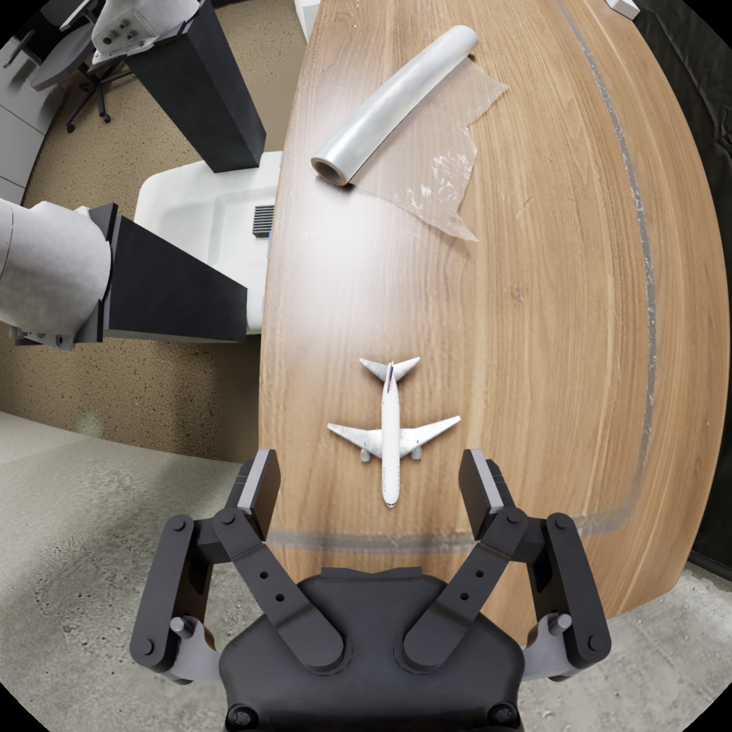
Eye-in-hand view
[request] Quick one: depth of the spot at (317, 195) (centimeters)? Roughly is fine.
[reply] 31 centimetres
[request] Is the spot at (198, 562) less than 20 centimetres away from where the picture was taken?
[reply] yes
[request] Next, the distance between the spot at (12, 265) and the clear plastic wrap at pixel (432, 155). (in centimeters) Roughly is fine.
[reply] 43 centimetres
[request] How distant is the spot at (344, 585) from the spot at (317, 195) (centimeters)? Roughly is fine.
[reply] 33 centimetres
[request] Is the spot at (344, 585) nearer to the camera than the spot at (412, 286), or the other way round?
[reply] the spot at (344, 585)
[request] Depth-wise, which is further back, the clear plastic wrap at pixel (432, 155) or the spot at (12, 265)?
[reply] the clear plastic wrap at pixel (432, 155)
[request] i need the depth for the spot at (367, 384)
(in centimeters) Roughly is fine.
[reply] 32 centimetres
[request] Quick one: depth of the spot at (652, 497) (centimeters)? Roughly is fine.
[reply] 33 centimetres
